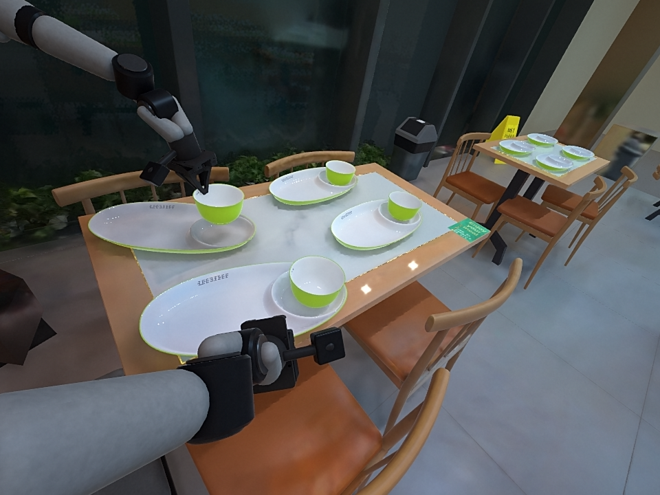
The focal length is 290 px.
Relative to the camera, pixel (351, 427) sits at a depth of seventy-five centimetres.
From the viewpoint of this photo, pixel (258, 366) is thirty centimetres away.
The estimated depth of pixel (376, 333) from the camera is one hundred one centimetres.
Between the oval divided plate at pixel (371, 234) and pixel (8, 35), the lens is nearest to pixel (8, 35).
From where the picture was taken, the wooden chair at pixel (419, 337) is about one hundred one centimetres away.
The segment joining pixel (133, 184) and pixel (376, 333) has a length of ninety-four centimetres.
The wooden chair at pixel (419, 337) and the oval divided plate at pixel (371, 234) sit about forty-two centimetres from each other.
